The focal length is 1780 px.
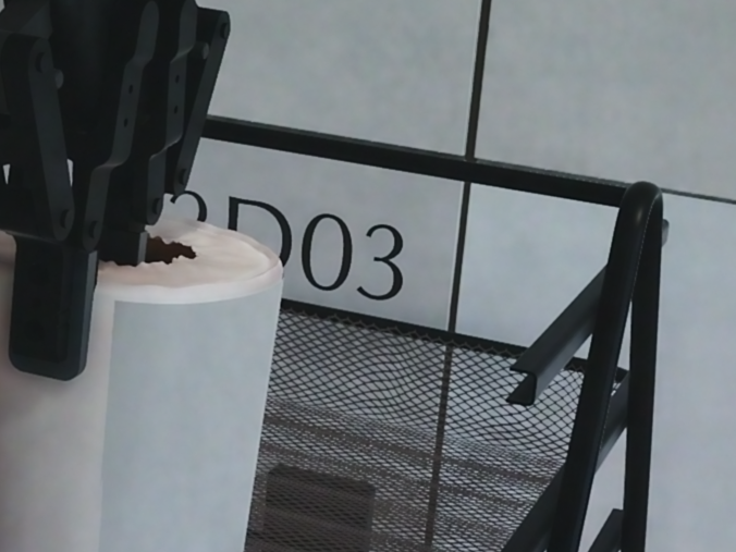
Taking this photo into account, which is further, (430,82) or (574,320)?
(430,82)

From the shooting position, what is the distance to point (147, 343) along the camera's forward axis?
19.60 inches

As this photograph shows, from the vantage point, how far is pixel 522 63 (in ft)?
2.565

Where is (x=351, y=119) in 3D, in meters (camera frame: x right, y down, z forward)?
(-0.008, -0.072, 0.815)

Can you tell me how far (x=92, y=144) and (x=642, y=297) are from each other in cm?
25.1

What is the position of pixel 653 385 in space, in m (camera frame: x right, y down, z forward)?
(0.109, 0.042, 0.680)

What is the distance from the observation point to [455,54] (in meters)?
0.791

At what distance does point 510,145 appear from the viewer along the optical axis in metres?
0.792

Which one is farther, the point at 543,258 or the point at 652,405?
the point at 543,258

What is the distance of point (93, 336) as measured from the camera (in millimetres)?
496

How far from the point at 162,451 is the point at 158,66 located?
0.109 metres

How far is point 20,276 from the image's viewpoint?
48.5 cm

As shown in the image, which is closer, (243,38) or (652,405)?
(652,405)

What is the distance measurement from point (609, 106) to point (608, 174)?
0.099 ft

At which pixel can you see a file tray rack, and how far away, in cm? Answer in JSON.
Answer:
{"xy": [598, 403], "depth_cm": 58.6}

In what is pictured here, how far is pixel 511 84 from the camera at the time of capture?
786 mm

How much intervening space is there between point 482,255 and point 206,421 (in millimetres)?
313

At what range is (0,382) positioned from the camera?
50.7 centimetres
